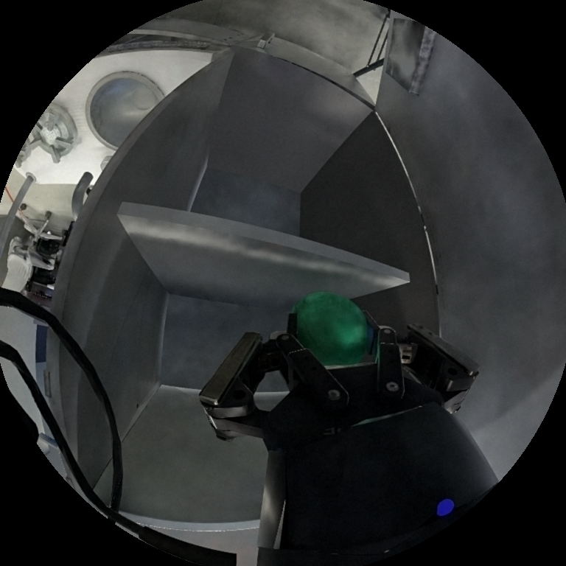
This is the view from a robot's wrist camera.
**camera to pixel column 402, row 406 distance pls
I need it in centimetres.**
6.2 cm

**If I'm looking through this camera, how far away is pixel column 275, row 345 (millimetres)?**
123 mm

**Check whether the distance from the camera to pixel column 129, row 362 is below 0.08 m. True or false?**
false

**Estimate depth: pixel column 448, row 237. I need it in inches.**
4.9 in

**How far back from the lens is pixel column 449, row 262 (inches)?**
4.9 in

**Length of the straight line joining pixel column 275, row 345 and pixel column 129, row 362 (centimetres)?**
13.3 cm

